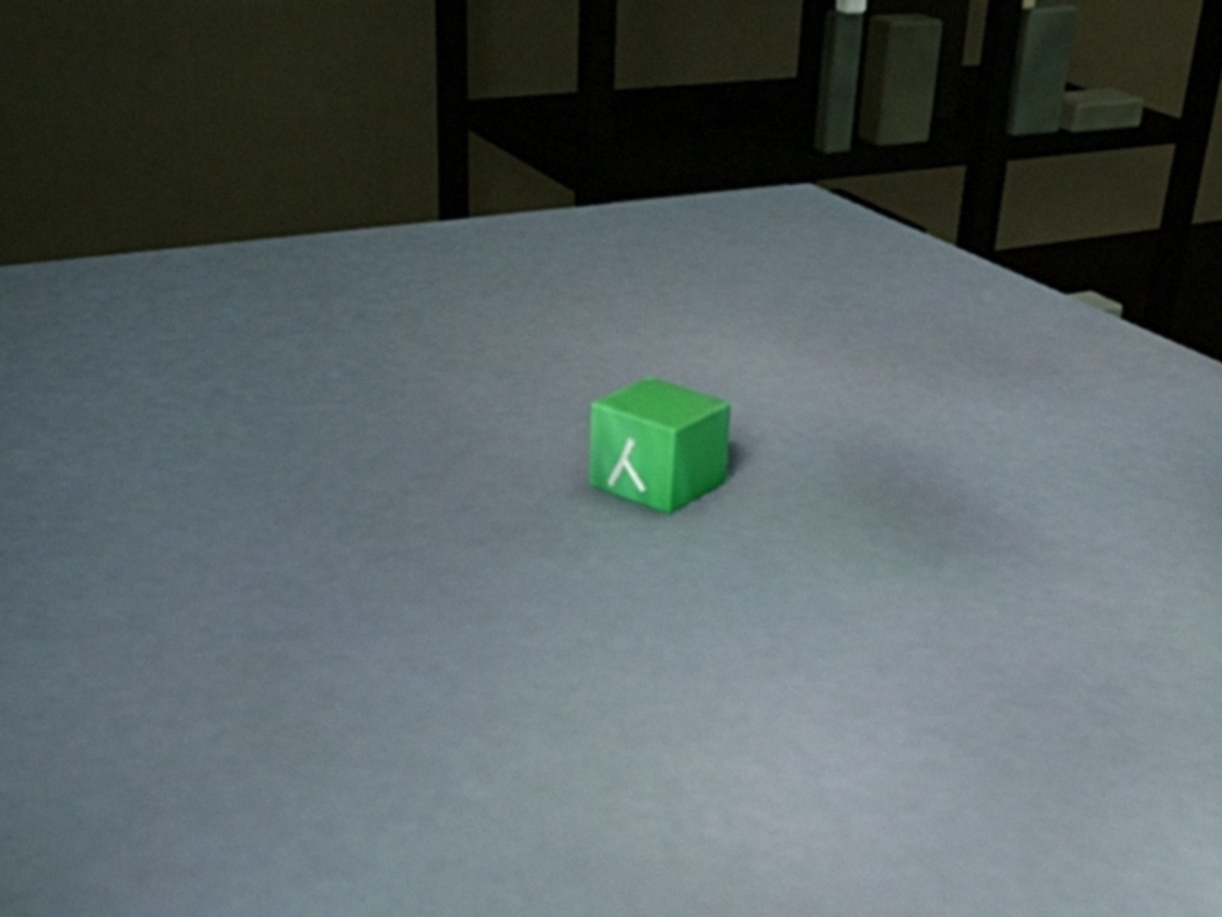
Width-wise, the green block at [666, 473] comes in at four centimetres.
